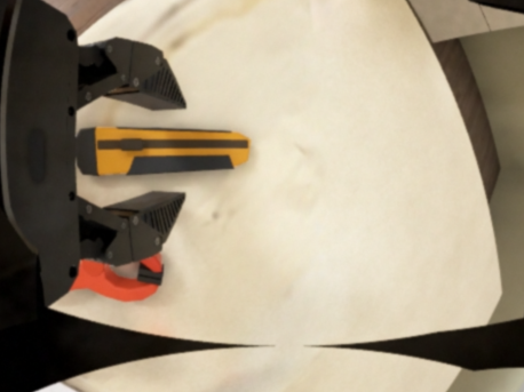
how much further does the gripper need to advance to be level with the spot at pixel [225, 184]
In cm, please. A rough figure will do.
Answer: Approximately 4 cm.
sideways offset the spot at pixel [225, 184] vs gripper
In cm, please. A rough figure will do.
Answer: Should be 3 cm right.
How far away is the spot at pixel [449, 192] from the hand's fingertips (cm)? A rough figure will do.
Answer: It's 44 cm.
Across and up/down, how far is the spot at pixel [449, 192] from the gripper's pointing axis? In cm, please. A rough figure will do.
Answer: You'd move 36 cm right and 7 cm down.
